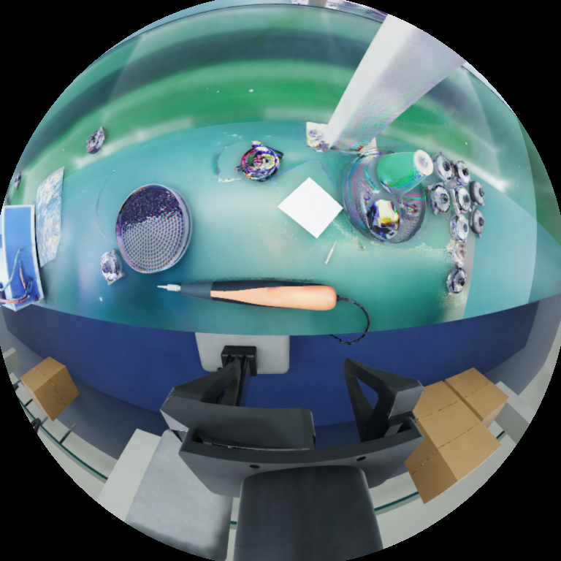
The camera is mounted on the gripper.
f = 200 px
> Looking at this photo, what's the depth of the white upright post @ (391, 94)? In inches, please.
3.6
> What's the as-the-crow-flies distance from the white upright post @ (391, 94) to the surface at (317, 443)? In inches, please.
84.4
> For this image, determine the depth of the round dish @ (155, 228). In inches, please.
9.4
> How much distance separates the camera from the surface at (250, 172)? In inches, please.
8.9
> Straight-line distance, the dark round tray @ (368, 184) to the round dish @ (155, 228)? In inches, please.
11.9
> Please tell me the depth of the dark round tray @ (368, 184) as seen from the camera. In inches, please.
9.0
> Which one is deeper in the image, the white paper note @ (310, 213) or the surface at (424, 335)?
surface at (424, 335)
